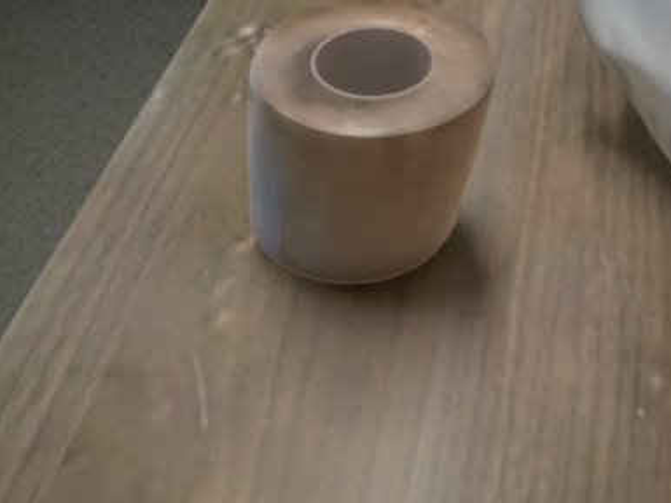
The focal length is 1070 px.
Give me the range from the camera to the tape roll at (348,189). In millimetres, please. 238 millimetres
Distance of the point at (401,206) from the lens? In millimetres, please. 245 millimetres
distance camera the point at (114,297)
In millimetres, please. 275 millimetres
i need the depth for the point at (180,91)
In millimetres, please. 341 millimetres
Tell me how far it is between the tape roll at (348,189) and the point at (415,226). In millimetres, please. 25 millimetres
For the log: distance between the point at (6,481) and the point at (444,418)? In millimetres, please. 98 millimetres
Please report the distance between the lens and the point at (444,418). In millimetres, please. 241 millimetres
